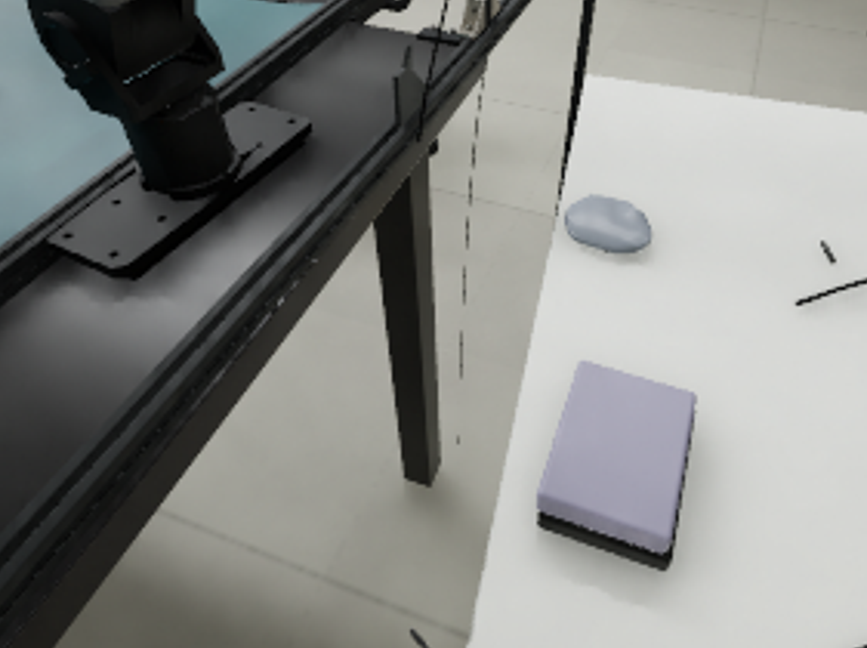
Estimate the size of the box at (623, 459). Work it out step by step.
Actual size ≈ 9.3 cm
Endpoints: (598, 549), (647, 379)
Size in the image = sqrt((647 - 598)^2 + (549 - 379)^2) = 177 px
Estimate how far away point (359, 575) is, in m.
1.016
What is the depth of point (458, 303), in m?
1.431
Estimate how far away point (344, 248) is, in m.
0.470
